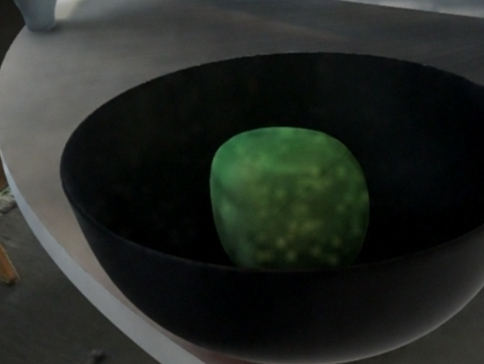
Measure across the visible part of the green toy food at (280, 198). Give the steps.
Real span: about 5.7 cm
Edges: (211, 198), (368, 198)
Span in pixels = 368 - 211 = 157 px
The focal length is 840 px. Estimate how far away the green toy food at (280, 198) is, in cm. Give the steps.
Depth = focal length * real span / span in pixels = 840 * 5.7 / 157 = 30.5 cm
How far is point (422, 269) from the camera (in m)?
0.240
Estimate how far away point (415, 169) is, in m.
0.359
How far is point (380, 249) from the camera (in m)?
0.345
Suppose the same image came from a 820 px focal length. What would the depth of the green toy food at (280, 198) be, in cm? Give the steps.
Depth = focal length * real span / span in pixels = 820 * 5.7 / 157 = 29.8 cm
